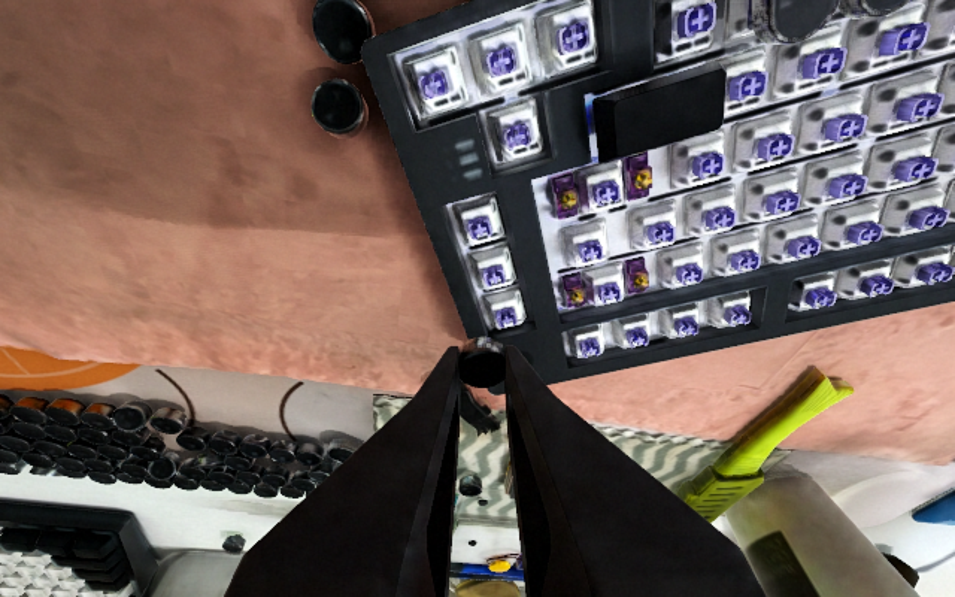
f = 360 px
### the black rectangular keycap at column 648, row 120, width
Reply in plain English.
Around 0.017 meters, I'd say.

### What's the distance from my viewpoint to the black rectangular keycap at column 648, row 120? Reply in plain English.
It's roughly 0.094 meters from the lens.

